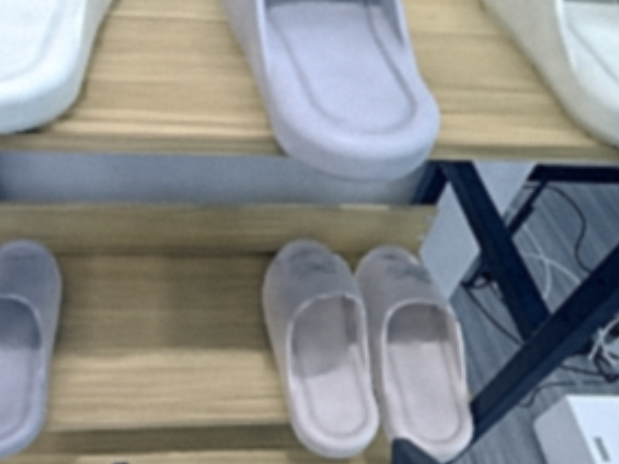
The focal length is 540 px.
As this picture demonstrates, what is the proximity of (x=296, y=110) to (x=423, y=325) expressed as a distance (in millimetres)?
456

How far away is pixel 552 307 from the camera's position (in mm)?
1431

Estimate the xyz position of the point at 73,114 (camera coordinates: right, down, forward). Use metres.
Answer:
(-0.130, -0.064, 0.286)

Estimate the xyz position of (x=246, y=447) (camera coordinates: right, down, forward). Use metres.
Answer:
(-0.090, 0.301, 0.729)

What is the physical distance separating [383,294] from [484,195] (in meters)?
0.151

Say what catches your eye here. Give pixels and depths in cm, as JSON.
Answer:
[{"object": "grey slipper", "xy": [320, 36], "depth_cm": 33.7}]

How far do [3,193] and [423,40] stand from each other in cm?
53.0

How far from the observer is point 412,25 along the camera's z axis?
1.371 ft

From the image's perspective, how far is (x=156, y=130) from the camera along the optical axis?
0.289 m

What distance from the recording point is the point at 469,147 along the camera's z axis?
328 mm

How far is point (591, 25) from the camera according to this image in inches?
15.79

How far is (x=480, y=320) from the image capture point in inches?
53.53

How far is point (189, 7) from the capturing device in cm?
38.7

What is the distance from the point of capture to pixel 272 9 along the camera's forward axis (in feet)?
1.149

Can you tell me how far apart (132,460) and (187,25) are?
1.867ft

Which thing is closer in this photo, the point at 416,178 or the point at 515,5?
the point at 515,5
